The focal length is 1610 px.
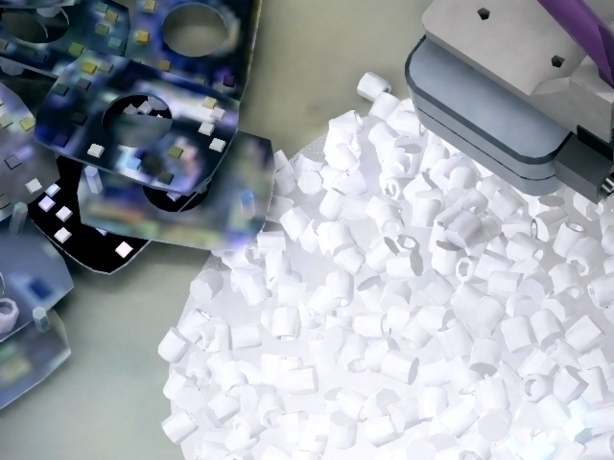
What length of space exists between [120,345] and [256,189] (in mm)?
65

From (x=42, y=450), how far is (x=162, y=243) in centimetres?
7.7

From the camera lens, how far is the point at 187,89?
511mm

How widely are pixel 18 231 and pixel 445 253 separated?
0.137 meters

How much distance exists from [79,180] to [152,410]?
78mm

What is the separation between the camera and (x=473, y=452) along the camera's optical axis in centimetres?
42.4

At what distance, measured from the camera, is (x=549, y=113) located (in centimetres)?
34.5

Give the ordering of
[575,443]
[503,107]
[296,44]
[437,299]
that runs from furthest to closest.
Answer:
[296,44] → [437,299] → [575,443] → [503,107]

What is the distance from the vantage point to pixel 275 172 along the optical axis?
0.514 m

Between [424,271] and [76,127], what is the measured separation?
118 millimetres

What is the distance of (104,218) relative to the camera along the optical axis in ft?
1.651

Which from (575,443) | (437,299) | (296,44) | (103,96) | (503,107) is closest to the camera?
(503,107)

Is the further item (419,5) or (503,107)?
(419,5)

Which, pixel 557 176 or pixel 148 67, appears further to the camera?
pixel 148 67

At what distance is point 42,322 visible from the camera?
0.489 metres

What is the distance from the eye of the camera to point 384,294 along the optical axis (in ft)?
1.515

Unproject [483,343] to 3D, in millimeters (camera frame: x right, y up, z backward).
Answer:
(48, -31, -436)

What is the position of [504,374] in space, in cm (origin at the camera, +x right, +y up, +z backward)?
(5.3, -3.9, -43.2)

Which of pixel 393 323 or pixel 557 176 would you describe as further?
pixel 393 323

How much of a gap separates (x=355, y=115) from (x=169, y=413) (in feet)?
0.375

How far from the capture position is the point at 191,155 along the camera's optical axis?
0.497m

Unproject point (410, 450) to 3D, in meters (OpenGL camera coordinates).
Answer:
(0.028, -0.060, -0.433)

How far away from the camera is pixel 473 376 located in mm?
436
